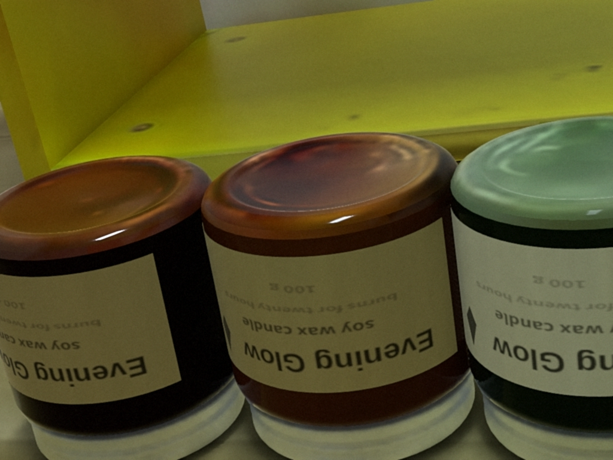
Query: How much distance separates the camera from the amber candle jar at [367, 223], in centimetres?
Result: about 24.9 cm
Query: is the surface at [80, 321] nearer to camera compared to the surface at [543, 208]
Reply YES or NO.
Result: NO
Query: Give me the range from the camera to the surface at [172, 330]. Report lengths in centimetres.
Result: about 27.8 cm
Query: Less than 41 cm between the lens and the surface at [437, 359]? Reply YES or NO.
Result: YES
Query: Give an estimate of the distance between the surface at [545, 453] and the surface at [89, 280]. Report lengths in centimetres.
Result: about 11.0 cm
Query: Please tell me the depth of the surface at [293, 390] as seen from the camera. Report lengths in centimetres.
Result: about 26.6 cm
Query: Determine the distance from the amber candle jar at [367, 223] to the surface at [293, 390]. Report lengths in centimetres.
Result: about 4.5 cm
